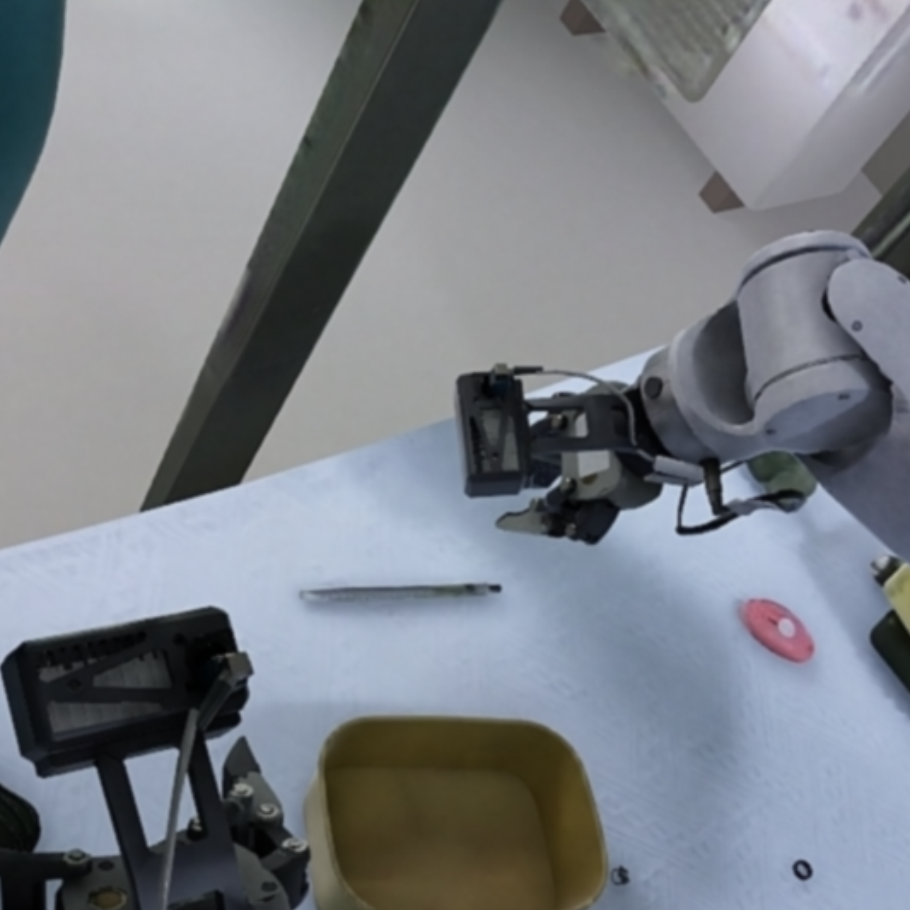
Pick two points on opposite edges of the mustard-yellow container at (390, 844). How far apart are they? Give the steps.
Physical span ≈ 17.3 cm
Opposite edges: (306, 832), (600, 820)
Span in pixels = √((600 − 306)² + (832 − 820)²) = 294 px
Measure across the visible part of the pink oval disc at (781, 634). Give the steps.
Physical span ≈ 6.0 cm
Opposite edges: (747, 600), (808, 660)
Span in pixels = √((808 − 747)² + (660 − 600)²) = 86 px
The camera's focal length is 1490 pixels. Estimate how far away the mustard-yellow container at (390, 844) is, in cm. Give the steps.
Distance = focal length × physical span / span in pixels = 1490 × 17.3 / 294 = 87.7 cm
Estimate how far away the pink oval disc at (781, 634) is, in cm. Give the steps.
Distance = focal length × physical span / span in pixels = 1490 × 6.0 / 86 = 104.0 cm
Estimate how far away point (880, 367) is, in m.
0.736
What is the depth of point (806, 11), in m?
2.561
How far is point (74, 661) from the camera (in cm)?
43.5
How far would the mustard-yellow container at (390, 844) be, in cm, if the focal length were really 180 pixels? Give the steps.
Distance = focal length × physical span / span in pixels = 180 × 17.3 / 294 = 10.6 cm
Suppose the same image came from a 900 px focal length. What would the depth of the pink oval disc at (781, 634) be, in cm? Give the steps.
Distance = focal length × physical span / span in pixels = 900 × 6.0 / 86 = 62.8 cm
